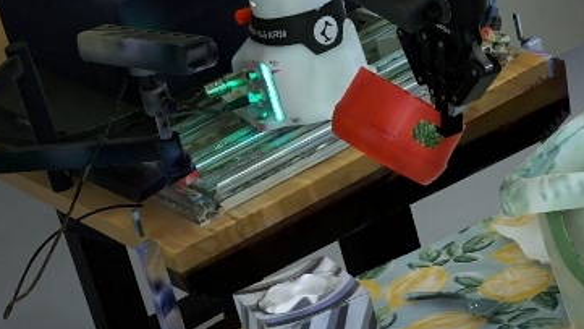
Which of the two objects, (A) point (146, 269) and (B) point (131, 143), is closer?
(B) point (131, 143)

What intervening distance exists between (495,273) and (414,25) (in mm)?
579

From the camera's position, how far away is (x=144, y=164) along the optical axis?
2396mm

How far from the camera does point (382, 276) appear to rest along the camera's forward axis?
2.177m

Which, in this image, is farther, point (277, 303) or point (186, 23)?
point (186, 23)

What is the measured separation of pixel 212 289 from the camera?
2.283 meters

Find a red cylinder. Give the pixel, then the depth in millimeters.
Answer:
[376,117], 1763 millimeters

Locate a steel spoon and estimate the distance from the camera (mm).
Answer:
[481, 310], 2043 mm

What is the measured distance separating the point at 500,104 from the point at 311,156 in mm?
292

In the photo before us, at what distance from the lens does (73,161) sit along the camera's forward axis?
6.332 ft

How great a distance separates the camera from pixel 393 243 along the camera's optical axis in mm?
2439

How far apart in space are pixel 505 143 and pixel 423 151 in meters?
0.747

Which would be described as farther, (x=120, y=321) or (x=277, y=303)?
(x=120, y=321)

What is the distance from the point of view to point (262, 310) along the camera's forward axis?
189.5cm

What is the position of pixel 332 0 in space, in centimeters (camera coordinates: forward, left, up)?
(234.7, -5.1, 20.5)

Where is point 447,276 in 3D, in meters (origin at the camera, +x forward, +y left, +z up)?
(2.136, -0.178, -0.128)

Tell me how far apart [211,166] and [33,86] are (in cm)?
25.9

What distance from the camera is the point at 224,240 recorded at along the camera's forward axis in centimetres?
226.4

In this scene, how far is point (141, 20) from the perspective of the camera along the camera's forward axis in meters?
2.483
